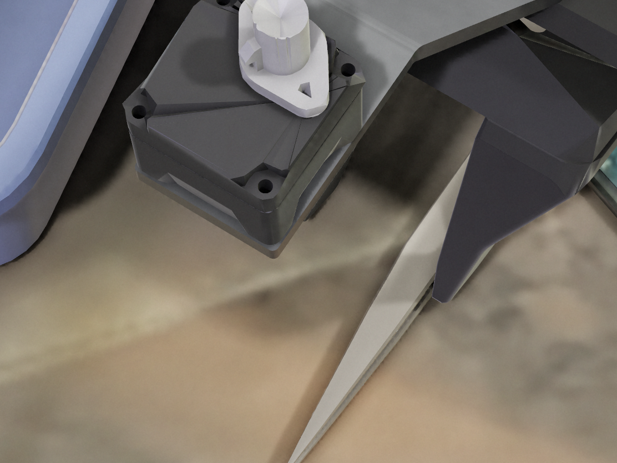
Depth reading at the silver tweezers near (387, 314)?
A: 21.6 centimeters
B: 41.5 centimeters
B
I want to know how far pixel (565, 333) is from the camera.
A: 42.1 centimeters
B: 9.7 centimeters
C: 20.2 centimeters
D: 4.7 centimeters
A
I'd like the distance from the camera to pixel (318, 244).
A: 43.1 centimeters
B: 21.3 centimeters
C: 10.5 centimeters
A
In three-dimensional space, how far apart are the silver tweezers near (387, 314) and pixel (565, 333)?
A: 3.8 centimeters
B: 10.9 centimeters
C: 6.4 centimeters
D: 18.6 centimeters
A
